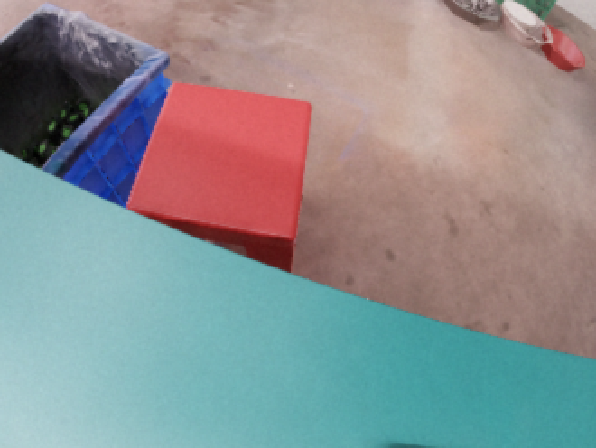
Question: Distance of the spot at (235,20) from the lens?
[a] 1.9 m
[b] 1.3 m
Answer: b

Question: Distance of the spot at (560,322) from the lens?
[a] 1.1 m
[b] 1.7 m
Answer: a

Question: Distance of the spot at (436,102) from the lens?
[a] 1.3 m
[b] 0.6 m
[c] 2.7 m
Answer: a

